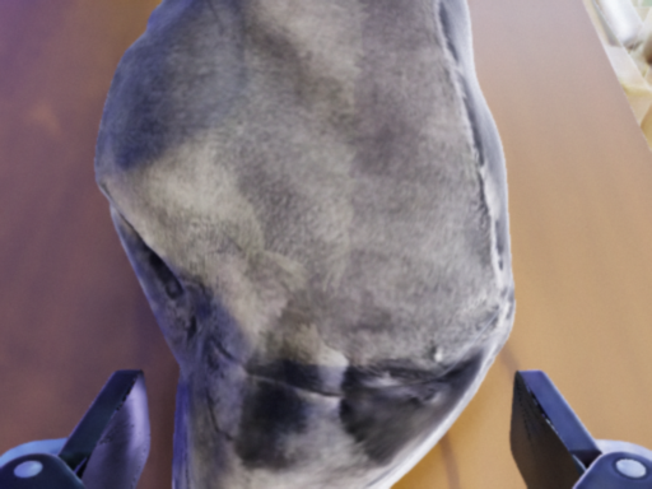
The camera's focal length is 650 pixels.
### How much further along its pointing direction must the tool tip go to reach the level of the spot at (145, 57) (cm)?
0.7 cm.

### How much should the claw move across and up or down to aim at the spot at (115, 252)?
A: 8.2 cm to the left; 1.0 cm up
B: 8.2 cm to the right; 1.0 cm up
A: 8.2 cm to the left; 1.0 cm up

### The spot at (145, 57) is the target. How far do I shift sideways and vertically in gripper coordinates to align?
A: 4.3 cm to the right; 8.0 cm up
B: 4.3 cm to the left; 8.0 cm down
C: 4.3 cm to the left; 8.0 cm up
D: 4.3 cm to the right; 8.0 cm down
C: 4.3 cm to the left; 8.0 cm up

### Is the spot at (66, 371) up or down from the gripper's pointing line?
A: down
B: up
A: down

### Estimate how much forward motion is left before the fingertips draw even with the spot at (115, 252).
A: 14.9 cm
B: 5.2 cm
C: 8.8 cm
C: 8.8 cm

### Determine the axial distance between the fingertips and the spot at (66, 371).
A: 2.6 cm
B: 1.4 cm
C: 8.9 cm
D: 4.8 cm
D: 4.8 cm

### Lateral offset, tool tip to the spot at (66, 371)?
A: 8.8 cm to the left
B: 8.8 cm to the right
A: 8.8 cm to the left

